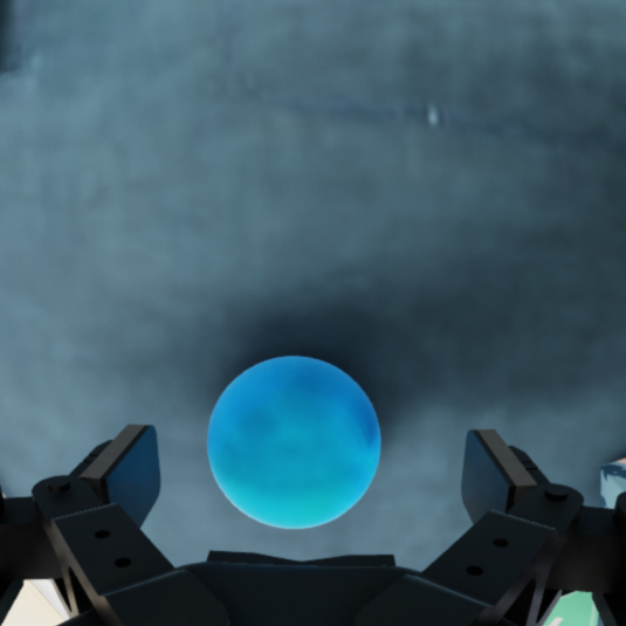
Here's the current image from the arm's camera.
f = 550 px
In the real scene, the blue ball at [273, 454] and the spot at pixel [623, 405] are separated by 134mm, point to point.
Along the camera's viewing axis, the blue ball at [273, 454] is 133mm out.
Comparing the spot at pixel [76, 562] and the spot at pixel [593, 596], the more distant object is the spot at pixel [593, 596].
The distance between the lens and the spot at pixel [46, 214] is 173mm.
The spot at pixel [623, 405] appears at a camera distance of 181mm.
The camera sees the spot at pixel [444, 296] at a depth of 176mm.
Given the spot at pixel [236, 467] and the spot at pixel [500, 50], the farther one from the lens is the spot at pixel [500, 50].
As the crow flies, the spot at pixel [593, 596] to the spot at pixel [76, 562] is 101mm.
